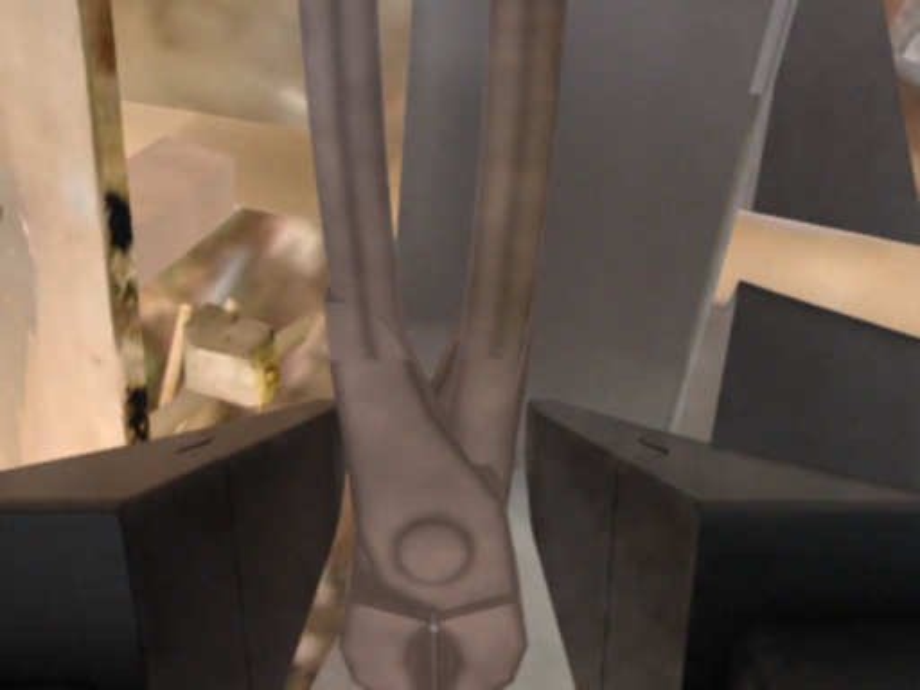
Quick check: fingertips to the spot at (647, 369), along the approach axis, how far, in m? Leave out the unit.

0.122

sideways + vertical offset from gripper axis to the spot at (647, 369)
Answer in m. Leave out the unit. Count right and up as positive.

(+0.055, -0.046)

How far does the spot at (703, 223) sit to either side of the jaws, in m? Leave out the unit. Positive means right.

+0.064

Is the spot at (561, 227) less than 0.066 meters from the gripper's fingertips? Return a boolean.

False

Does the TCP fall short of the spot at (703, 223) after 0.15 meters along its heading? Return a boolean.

False

